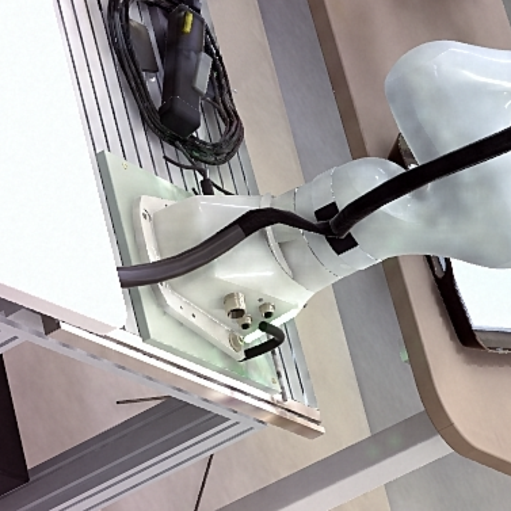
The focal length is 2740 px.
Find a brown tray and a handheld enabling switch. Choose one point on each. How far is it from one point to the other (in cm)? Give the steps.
Brown tray: at (475, 339), depth ≈ 317.9 cm
Handheld enabling switch: at (178, 80), depth ≈ 309.7 cm
Gap in the image plane ≈ 44.8 cm
Depth gap = 317.9 − 309.7 = 8.2 cm
Distance = √(gap in the image plane² + depth gap²) = √(44.8² + 8.2²) = 45.5 cm
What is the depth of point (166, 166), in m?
3.076
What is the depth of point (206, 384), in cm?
292.1
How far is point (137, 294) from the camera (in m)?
2.856
